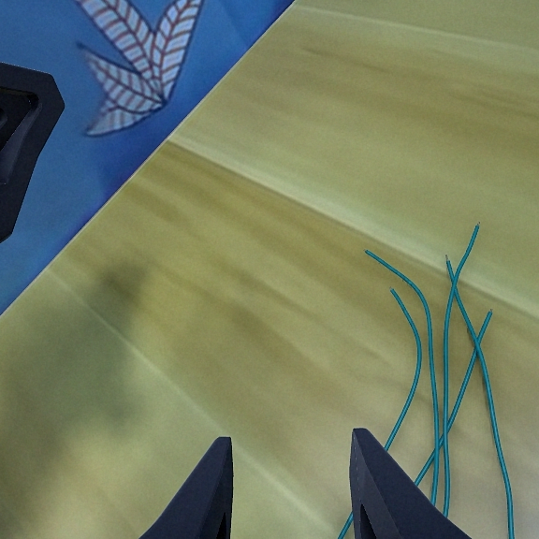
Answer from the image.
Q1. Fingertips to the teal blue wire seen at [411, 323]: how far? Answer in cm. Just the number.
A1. 16.9

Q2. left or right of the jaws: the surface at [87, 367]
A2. left

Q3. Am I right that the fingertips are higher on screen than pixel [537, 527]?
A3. Yes

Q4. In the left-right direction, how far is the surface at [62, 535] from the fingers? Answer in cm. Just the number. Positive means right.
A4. -12.3

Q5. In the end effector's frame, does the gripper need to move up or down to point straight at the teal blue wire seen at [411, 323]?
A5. down

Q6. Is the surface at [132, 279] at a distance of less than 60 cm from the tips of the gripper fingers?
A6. Yes

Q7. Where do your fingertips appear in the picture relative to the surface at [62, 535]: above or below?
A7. Above

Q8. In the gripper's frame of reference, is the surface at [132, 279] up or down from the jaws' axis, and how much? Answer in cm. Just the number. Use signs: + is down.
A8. 7.5

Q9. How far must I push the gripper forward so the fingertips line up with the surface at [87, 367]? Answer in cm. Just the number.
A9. 18.9

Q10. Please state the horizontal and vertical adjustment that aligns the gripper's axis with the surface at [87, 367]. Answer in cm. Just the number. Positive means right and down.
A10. [-12.9, 11.5]

